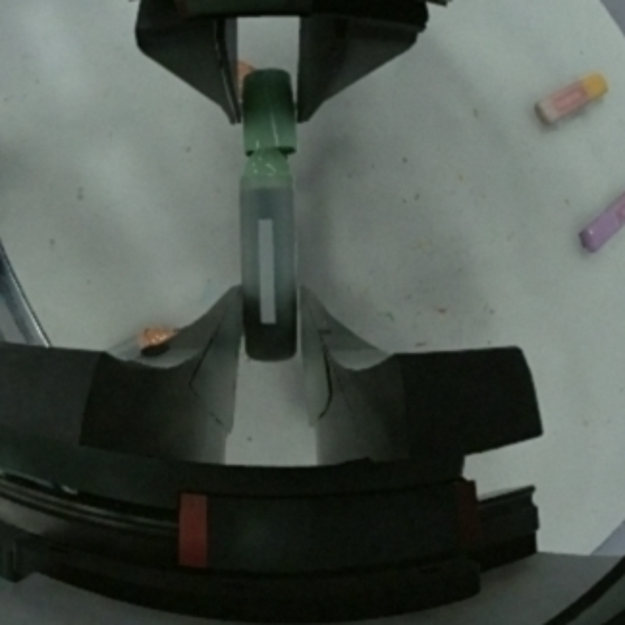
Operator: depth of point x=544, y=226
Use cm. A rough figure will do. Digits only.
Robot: 23
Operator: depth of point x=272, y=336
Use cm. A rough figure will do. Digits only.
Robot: 14
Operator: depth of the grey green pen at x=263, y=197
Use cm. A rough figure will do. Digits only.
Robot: 13
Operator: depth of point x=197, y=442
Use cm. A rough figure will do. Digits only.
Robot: 8
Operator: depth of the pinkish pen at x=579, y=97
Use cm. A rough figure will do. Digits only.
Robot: 20
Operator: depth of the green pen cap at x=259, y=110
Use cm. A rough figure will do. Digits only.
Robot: 13
